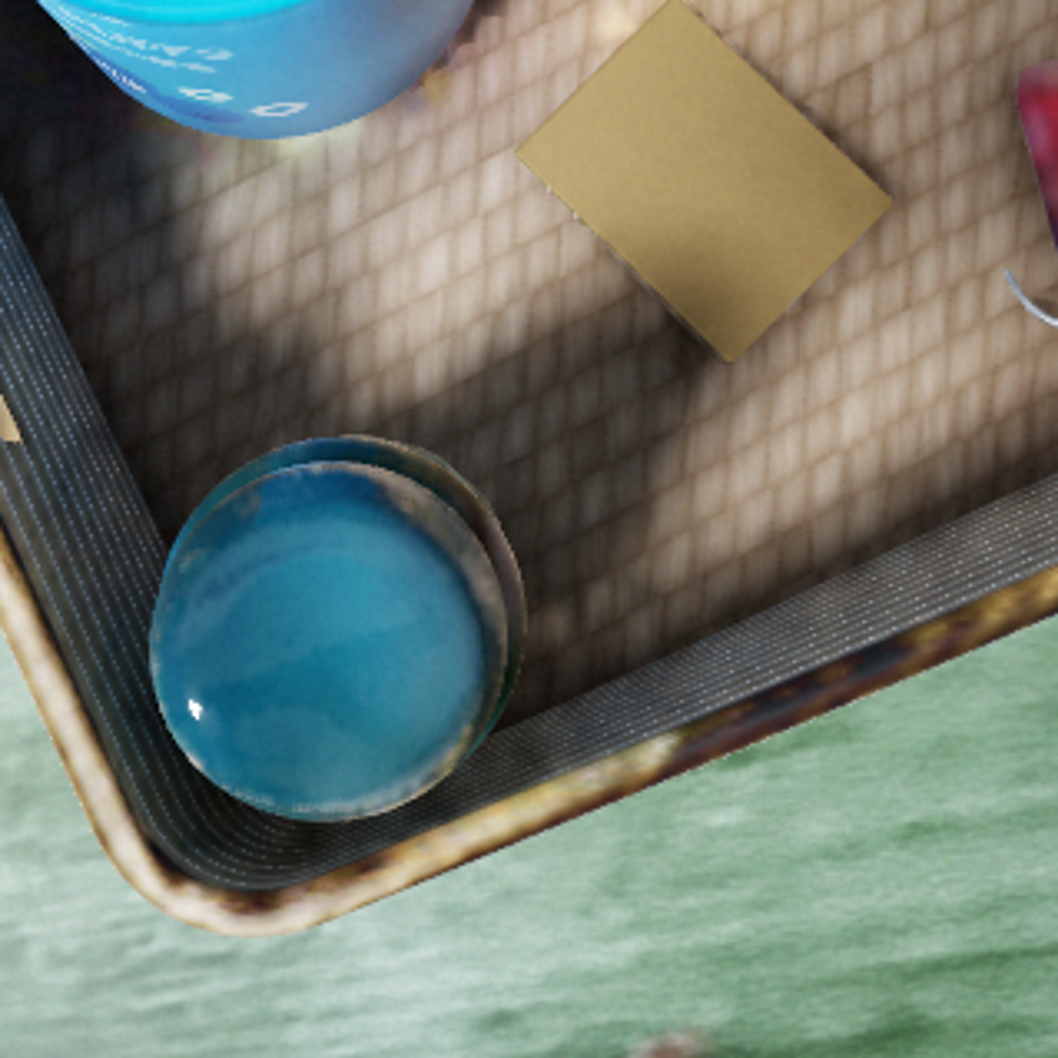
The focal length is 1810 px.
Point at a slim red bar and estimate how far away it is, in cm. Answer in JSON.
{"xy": [1056, 107], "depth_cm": 37.6}
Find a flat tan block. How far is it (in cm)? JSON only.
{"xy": [751, 164], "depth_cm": 37.8}
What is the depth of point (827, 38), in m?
0.385
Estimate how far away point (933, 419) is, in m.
0.383
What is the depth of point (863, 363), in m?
0.384
